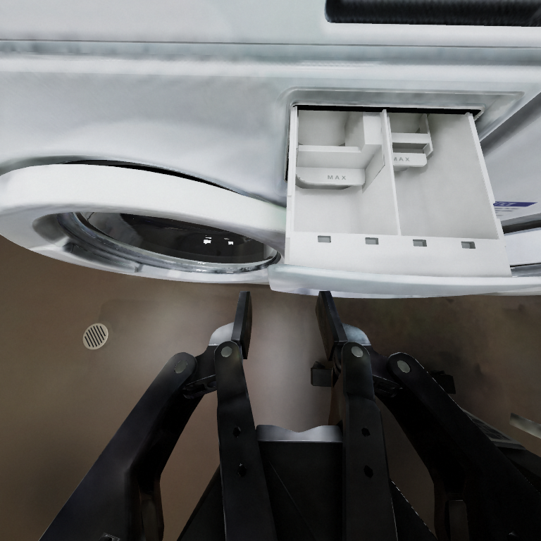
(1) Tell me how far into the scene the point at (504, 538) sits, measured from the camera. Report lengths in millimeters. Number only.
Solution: 45
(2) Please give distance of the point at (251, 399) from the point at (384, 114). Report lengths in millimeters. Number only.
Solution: 1032
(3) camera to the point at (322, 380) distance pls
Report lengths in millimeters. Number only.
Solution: 768
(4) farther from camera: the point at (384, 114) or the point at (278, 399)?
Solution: point at (278, 399)
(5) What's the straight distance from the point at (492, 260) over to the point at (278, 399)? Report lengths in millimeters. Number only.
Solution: 970
